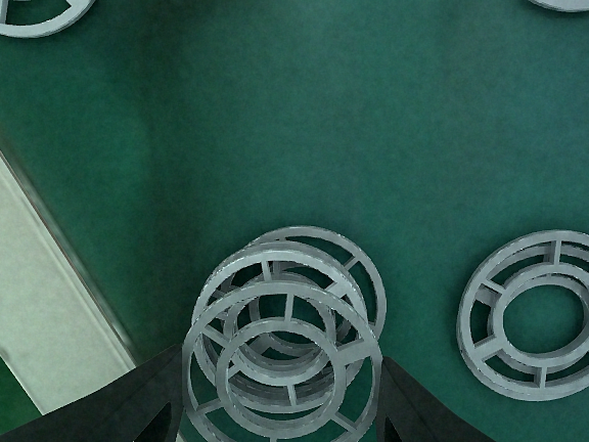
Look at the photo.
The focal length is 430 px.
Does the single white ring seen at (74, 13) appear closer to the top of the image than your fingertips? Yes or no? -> yes
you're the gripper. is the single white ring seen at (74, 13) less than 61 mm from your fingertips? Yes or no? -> no
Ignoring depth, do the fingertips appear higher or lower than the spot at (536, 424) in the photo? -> higher
